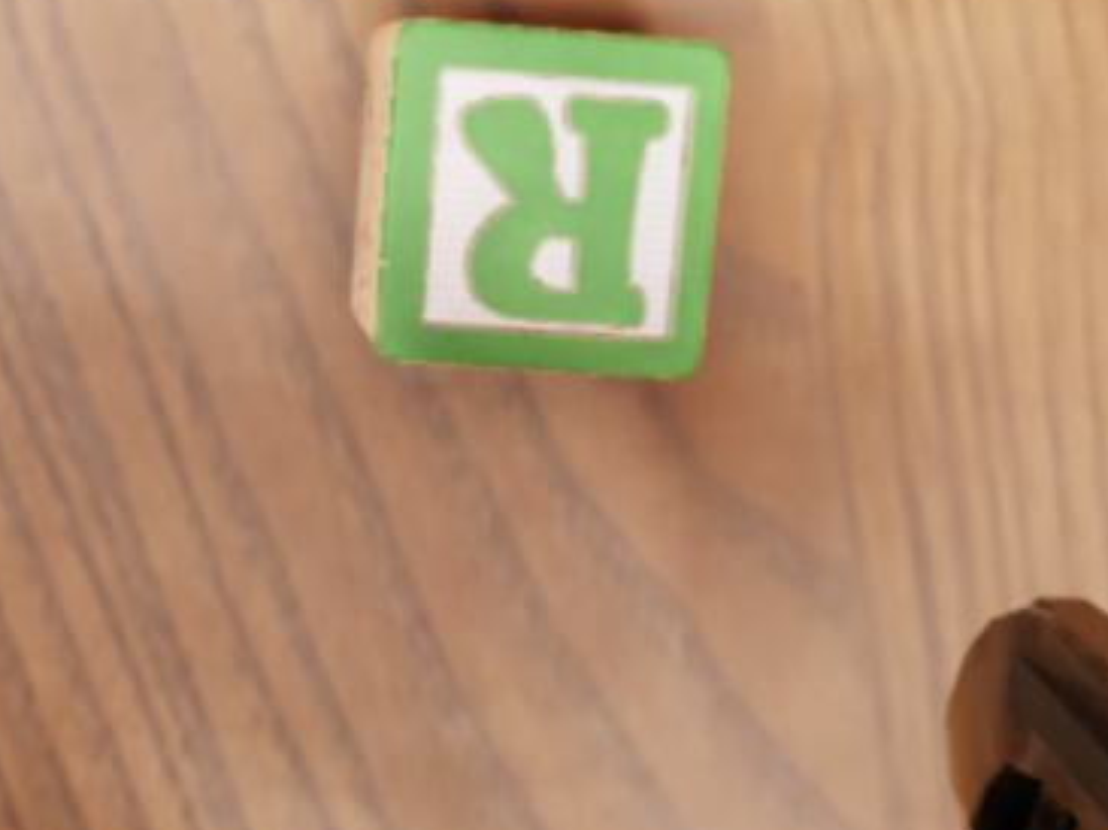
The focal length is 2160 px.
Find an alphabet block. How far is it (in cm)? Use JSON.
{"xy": [519, 137], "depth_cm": 18.8}
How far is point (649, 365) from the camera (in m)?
0.19
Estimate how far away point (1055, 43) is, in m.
0.22
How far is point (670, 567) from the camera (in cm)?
22.9
